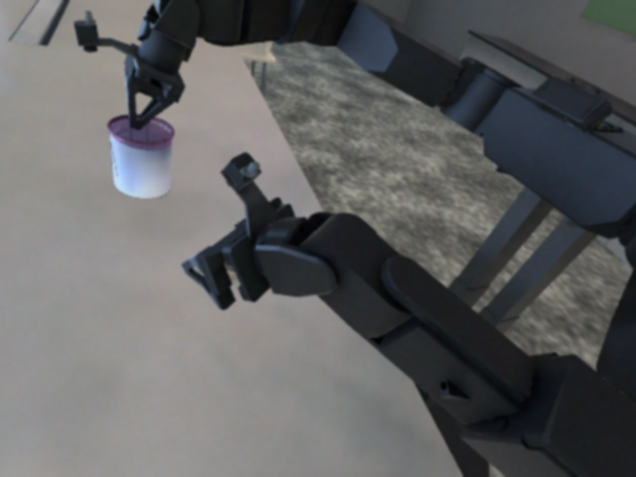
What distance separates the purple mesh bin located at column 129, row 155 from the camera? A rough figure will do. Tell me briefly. 52 cm, roughly.
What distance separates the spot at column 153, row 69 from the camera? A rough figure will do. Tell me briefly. 50 cm, roughly.
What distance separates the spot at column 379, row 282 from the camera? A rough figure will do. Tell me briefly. 33 cm, roughly.
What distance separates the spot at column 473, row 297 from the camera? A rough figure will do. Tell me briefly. 98 cm, roughly.
